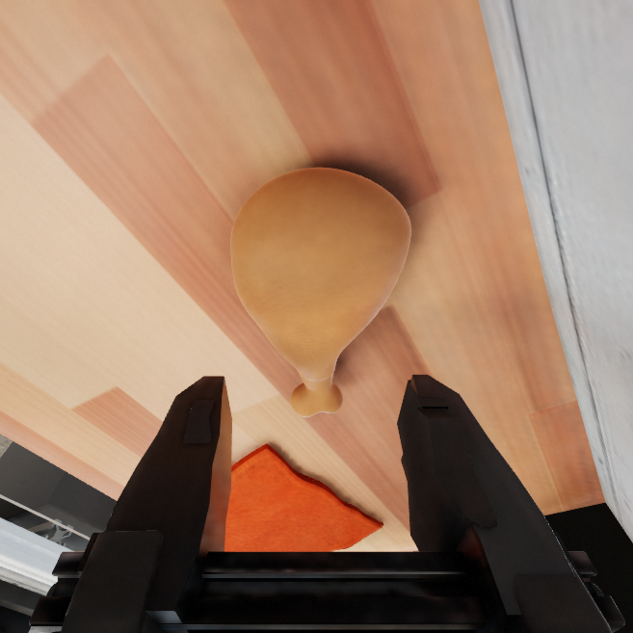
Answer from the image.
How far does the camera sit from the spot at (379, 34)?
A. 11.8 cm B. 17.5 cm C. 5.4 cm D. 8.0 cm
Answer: D.
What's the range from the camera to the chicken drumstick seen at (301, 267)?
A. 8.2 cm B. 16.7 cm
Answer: A.
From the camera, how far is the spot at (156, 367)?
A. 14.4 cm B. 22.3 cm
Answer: A.
